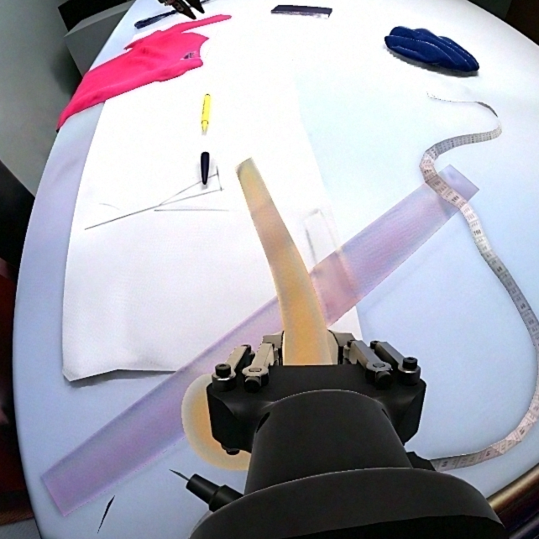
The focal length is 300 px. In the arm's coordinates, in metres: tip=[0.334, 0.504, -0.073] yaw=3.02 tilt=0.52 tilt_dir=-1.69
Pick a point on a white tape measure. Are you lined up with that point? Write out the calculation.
White tape measure: pixel (526, 311)
Going straight down, the gripper lands at: (304, 340)
Error right in the image ≈ 0.249 m
Error up in the image ≈ 0.015 m
Image right, in the arm's axes = (cos(yaw), sin(yaw)) = (cos(3.02), sin(3.02)) = (-0.993, 0.121)
Image up, in the arm's axes = (-sin(yaw), cos(yaw)) = (-0.121, -0.993)
Move = error right × image right + error up × image up = 0.249 × (-0.993, 0.121) + 0.015 × (-0.121, -0.993) = (-0.249, 0.015) m
Target = tip + move = (0.334, 0.504) + (-0.249, 0.015) = (0.085, 0.519) m
Length of the move = √((-0.249)² + 0.015²) = 0.249 m
Lined up (within 0.02 m)? 0.249 ≥ 0.02, so no
